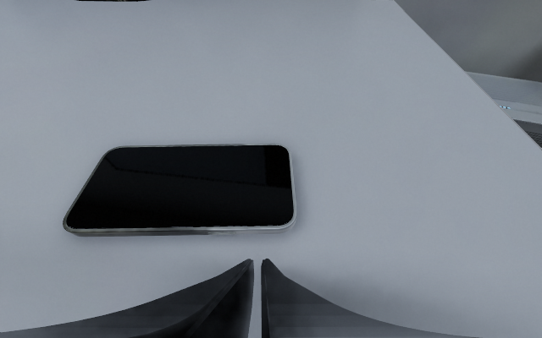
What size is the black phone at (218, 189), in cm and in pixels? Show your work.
Physical span ≈ 14.9 cm
Opposite edges: (79, 191), (294, 188)
Span in pixels = √((294 − 79)² + (191 − 188)²) = 215 px
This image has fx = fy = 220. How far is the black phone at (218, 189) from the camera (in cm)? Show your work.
Distance = focal length × physical span ÷ span in pixels = 220 × 14.9 ÷ 215 = 15.2 cm
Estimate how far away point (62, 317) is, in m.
0.114
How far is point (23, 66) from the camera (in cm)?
28.4
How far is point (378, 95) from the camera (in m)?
0.239
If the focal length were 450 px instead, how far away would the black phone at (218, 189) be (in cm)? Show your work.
Distance = focal length × physical span ÷ span in pixels = 450 × 14.9 ÷ 215 = 31.2 cm
